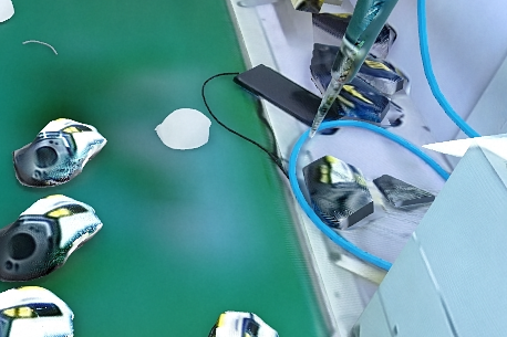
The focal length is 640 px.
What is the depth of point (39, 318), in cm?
54.4
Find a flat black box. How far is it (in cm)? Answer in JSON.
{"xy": [281, 95], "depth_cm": 94.9}
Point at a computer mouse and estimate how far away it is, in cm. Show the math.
Position in the image: (43, 243)
Edges: (22, 213), (59, 267)
Apparent span = sqrt((59 - 22)**2 + (267 - 213)**2) = 65 px
Actual span ~ 6.3 cm
Distance = focal length * actual span / apparent span = 640 * 6.3 / 65 = 62.0 cm
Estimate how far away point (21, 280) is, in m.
0.59
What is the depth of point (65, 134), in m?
0.72
